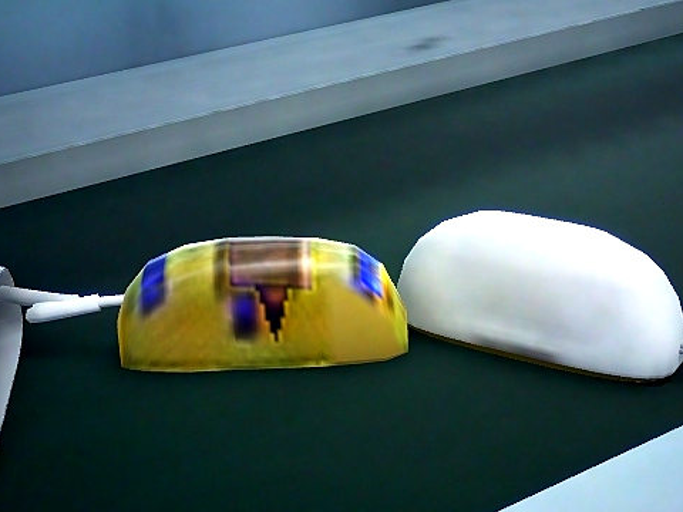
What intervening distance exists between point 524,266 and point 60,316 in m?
0.144

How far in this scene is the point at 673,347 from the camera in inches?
16.07

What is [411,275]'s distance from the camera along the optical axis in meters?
0.442

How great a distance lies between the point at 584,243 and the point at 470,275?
0.037m

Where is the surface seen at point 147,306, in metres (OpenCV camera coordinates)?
(-0.059, 0.015, 0.424)

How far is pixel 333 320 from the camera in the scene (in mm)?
425

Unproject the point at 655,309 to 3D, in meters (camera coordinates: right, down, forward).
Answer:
(0.091, 0.016, 0.404)

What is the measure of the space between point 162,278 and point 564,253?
120mm

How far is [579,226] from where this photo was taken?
1.390ft

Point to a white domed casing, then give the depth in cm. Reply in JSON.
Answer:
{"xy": [494, 265], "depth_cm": 42.2}

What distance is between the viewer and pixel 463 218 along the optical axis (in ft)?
1.432

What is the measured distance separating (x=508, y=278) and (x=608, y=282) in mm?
31

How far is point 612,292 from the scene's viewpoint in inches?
15.96

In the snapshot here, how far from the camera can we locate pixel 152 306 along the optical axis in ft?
1.389

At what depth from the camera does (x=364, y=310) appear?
0.425 metres

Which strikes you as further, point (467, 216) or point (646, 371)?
point (467, 216)
